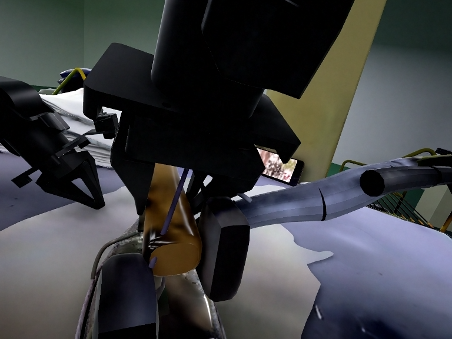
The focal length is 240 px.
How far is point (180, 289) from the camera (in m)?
0.187
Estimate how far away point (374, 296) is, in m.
0.319
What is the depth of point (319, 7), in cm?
9.5
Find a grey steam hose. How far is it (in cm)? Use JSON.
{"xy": [391, 176], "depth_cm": 13.6}
